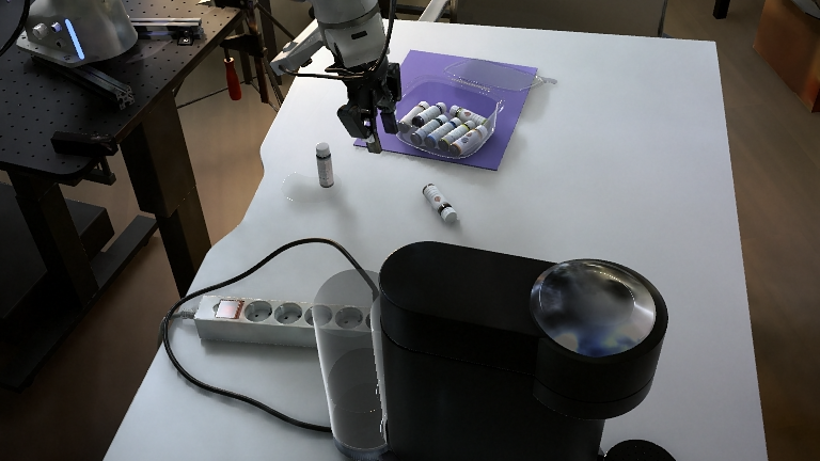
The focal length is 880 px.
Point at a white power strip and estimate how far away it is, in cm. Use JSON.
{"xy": [255, 324], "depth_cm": 118.2}
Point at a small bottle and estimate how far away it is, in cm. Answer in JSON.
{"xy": [434, 196], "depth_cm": 139.1}
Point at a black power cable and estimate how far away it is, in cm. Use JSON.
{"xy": [306, 426], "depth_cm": 109.5}
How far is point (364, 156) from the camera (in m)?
1.509
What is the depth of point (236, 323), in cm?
118.5
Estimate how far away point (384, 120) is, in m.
1.332
